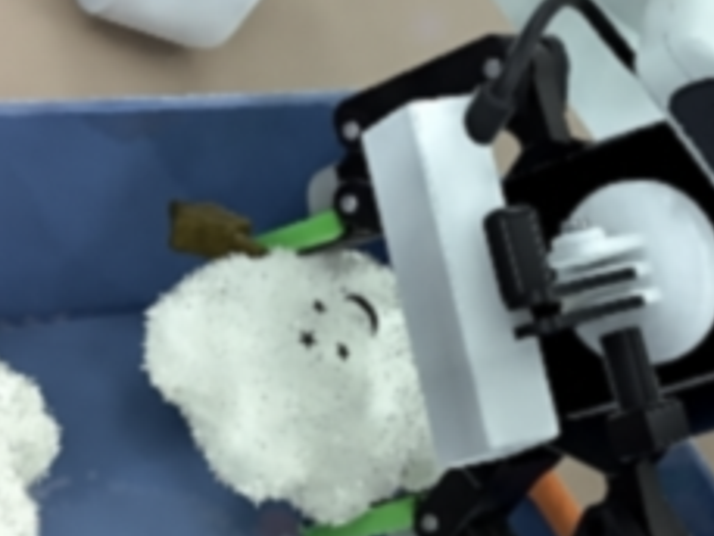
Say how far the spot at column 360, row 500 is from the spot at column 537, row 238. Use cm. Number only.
16.1
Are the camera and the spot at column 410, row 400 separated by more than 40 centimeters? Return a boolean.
True
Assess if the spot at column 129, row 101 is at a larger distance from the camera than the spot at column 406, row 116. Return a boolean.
True
